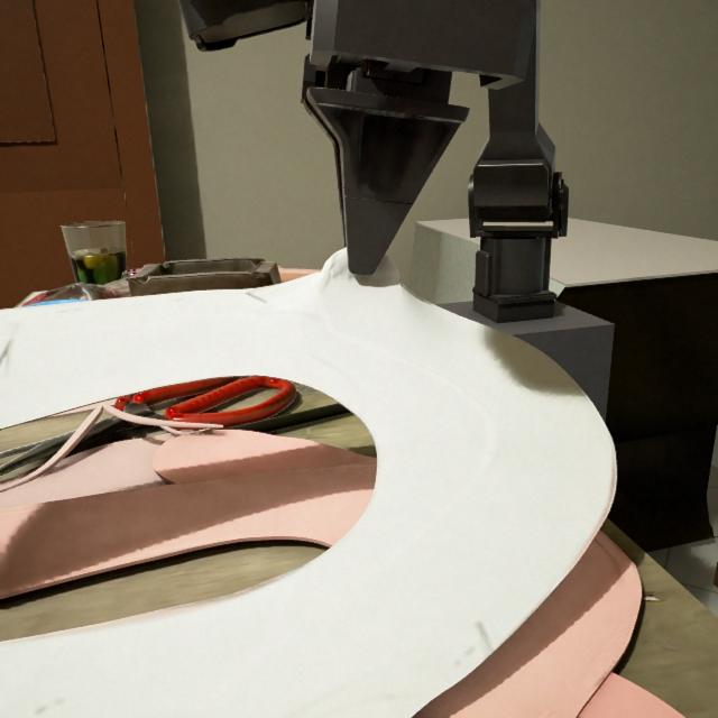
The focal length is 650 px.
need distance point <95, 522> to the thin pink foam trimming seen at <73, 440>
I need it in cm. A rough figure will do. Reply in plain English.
Point <95, 522> and the thin pink foam trimming seen at <73, 440> sit about 8 cm from each other.
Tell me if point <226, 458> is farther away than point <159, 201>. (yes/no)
No
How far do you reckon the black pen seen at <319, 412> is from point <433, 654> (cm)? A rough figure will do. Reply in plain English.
In the real scene, the black pen seen at <319, 412> and point <433, 654> are separated by 23 cm, point to point.
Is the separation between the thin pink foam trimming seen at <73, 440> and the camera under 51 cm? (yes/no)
Yes
